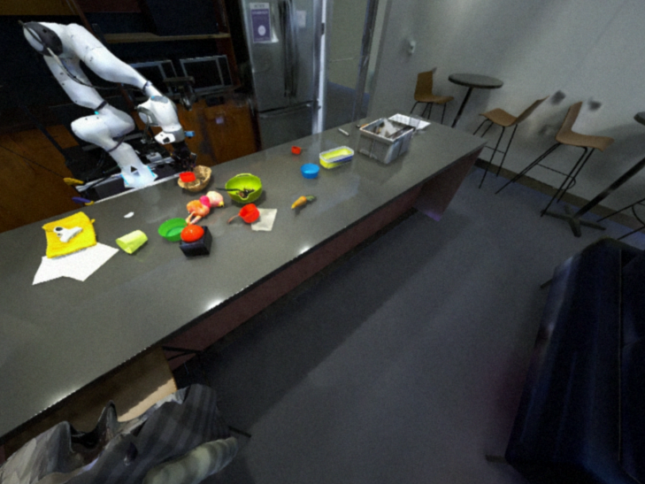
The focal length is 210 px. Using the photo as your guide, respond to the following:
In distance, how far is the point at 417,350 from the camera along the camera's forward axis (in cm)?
156.5

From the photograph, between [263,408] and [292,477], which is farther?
[263,408]

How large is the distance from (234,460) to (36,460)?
105.4cm

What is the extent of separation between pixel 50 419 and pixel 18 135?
2.483 m

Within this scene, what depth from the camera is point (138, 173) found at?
49.68 inches

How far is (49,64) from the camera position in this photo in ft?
2.956

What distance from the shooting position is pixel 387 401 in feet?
4.451

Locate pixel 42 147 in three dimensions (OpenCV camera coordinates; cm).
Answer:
(-251.8, -84.8, 185.4)

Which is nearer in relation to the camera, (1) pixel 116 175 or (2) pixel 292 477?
(2) pixel 292 477

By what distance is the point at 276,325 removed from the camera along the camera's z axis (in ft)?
5.360

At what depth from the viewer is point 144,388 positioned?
29.30 inches

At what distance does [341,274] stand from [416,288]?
26.16 inches

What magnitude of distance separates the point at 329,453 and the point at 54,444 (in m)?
1.222

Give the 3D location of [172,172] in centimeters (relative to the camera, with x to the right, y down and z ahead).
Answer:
(-103.9, -47.5, 145.3)

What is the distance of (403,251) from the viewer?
218.5 centimetres

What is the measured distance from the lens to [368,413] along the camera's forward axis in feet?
4.298

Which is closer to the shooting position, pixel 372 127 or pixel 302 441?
pixel 302 441
